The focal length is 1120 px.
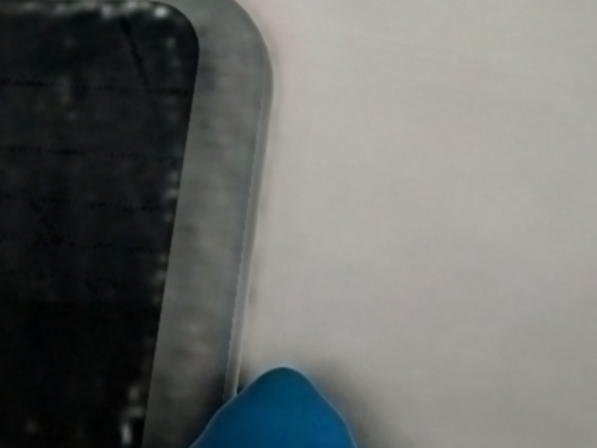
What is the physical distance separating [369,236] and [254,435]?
0.033 m

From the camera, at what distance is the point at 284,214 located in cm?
13.2

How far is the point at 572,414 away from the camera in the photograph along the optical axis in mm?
123

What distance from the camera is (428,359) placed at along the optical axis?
125 millimetres

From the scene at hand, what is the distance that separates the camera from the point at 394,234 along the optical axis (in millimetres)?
131

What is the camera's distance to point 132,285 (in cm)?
12.6

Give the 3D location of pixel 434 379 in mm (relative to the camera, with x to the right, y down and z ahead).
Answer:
(15, 17, 125)

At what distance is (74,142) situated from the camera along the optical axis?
0.434 feet

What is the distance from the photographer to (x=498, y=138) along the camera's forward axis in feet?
0.442

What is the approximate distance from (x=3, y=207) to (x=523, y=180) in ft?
0.200

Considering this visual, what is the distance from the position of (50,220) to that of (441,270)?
46mm

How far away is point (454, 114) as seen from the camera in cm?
13.6

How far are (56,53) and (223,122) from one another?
0.024m

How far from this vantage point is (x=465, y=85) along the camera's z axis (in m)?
0.137

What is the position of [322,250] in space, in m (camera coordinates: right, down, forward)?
(0.003, 0.003, 0.131)

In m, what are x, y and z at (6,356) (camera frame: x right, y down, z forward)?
(-0.033, 0.015, 0.123)
